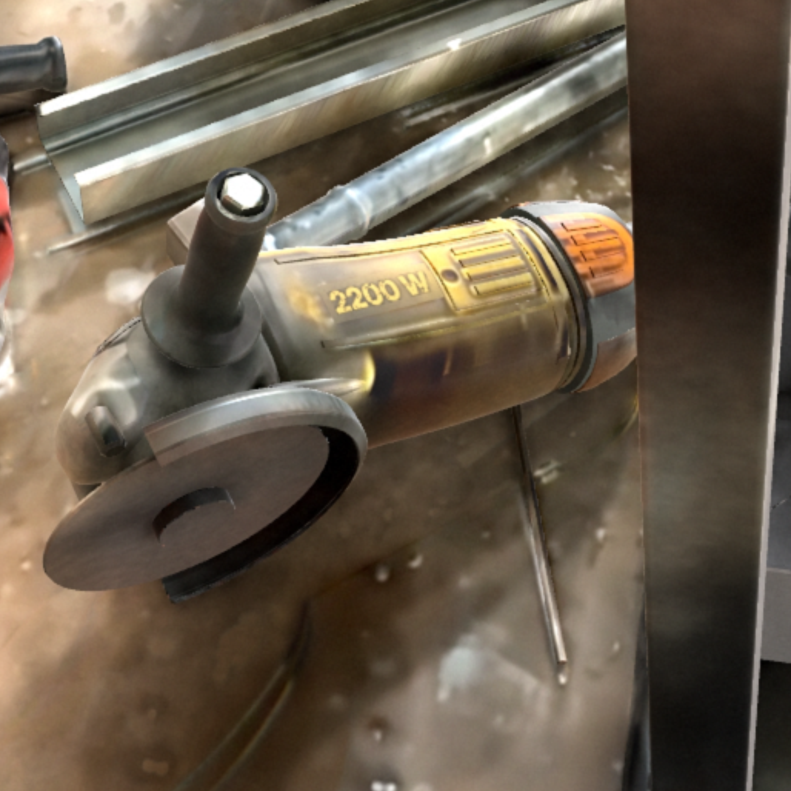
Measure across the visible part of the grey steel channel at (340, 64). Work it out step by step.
Physical size ≈ 7.8 cm
Edges: (319, 4), (360, 122)
Apparent size = sqrt((360 - 319)^2 + (122 - 4)^2) = 125 px
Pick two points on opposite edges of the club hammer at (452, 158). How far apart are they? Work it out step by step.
Physical size ≈ 3.0 cm
Edges: (438, 133), (462, 176)
Apparent size = sqrt((462 - 438)^2 + (176 - 133)^2) = 49 px
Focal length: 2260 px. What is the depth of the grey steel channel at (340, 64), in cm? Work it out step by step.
Depth = focal length * physical size / apparent size = 2260 * 7.8 / 125 = 141.0 cm
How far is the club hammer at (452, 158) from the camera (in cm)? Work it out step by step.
Depth = focal length * physical size / apparent size = 2260 * 3.0 / 49 = 138.4 cm
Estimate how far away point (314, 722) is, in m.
1.19
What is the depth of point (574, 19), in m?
1.42
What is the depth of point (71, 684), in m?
1.19
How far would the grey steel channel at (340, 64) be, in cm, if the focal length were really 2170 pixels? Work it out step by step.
Depth = focal length * physical size / apparent size = 2170 * 7.8 / 125 = 135.4 cm
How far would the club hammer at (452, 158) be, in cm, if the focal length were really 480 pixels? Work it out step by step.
Depth = focal length * physical size / apparent size = 480 * 3.0 / 49 = 29.4 cm
